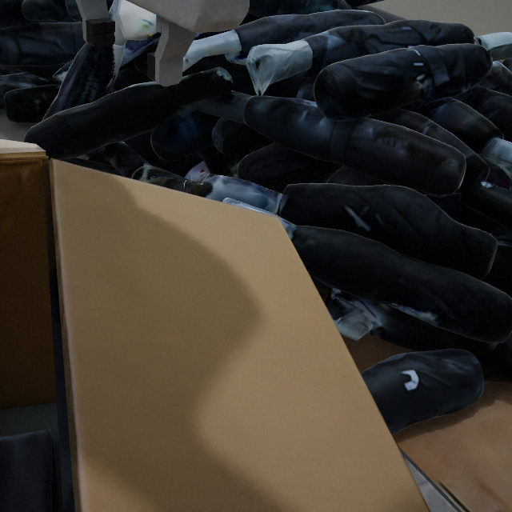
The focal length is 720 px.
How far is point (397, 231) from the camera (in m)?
0.672
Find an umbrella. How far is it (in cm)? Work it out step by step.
Pixel: (354, 263)
Endpoints: (384, 304), (402, 254)
Size in pixels = √((402 − 384)² + (304 − 254)²) = 53 px
True size ≈ 5.0 cm
Distance from the camera = focal length × true size ÷ size in pixels = 720 × 5.0 ÷ 53 = 67.9 cm
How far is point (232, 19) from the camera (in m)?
0.405
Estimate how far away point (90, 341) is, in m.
0.370
